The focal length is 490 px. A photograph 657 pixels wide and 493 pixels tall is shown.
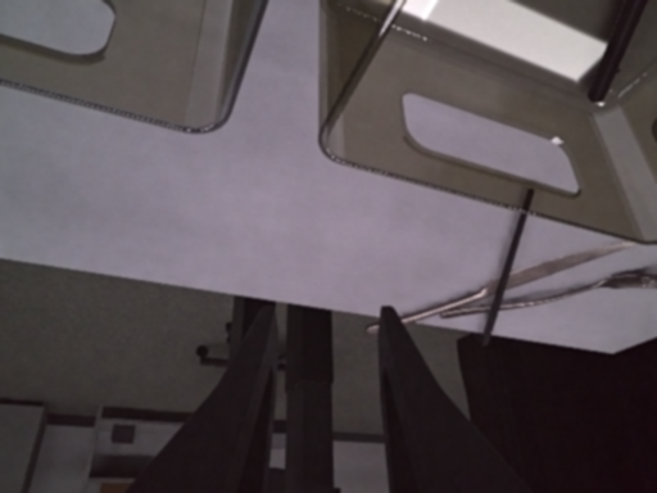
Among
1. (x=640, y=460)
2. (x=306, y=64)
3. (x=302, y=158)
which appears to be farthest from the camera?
(x=640, y=460)

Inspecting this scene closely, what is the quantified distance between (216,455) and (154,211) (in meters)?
0.242

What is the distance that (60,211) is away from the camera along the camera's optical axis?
0.969 feet

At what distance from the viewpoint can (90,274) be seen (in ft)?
5.542

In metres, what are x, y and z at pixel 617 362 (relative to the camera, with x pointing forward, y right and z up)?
(1.610, 0.958, -0.384)

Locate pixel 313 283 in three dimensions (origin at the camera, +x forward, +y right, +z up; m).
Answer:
(0.385, -0.012, -0.029)

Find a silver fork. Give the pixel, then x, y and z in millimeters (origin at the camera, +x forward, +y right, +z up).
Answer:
[644, 280], at (383, 249, -27)

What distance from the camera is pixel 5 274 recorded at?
1.682 metres

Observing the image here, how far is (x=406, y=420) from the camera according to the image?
0.093 m

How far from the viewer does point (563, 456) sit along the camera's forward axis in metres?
1.734

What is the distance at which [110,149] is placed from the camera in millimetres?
251

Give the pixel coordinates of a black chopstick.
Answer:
(598,82)

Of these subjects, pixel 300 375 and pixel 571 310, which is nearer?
pixel 571 310

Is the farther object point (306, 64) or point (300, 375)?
point (300, 375)

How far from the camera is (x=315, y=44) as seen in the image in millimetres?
201

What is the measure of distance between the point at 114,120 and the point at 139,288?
5.495 feet

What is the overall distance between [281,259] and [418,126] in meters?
0.152

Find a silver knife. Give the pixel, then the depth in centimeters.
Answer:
(547, 268), 36.9 centimeters

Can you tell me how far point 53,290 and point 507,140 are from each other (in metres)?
1.912

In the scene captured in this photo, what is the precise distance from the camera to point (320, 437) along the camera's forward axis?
0.680 meters
